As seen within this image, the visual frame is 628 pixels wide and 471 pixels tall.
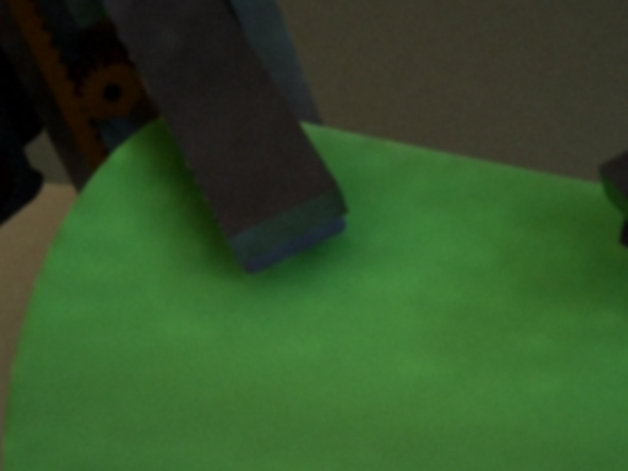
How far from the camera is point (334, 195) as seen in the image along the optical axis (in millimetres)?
184

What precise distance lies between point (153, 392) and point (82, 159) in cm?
11.9

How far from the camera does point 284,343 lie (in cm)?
18.5

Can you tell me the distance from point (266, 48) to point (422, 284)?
0.124 meters

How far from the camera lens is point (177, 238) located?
0.195m

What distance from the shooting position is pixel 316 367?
18.3 centimetres

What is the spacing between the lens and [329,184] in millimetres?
184

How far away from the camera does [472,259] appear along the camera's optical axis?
0.606 ft

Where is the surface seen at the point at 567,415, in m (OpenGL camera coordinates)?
(0.024, -0.017, -0.173)

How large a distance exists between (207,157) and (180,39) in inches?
0.88

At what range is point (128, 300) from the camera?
0.632ft

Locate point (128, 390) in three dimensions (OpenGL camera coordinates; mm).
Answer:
(-19, -16, -189)

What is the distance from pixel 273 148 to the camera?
0.190 m

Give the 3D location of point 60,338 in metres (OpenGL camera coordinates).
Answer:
(-0.027, -0.011, -0.193)

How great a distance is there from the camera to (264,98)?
7.75 inches
